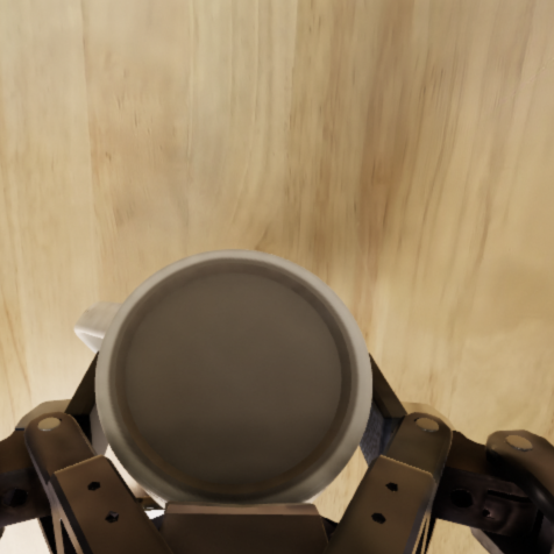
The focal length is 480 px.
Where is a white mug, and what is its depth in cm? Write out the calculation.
Position in the image: (214, 355)
Endpoints: (100, 421), (366, 346)
Size in pixels = √((366 − 100)² + (421 − 346)²) = 276 px
True size ≈ 6.7 cm
Depth = focal length × true size / size in pixels = 480 × 6.7 / 276 = 11.7 cm
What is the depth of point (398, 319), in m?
0.261
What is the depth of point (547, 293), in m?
0.247
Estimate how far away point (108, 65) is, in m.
0.235
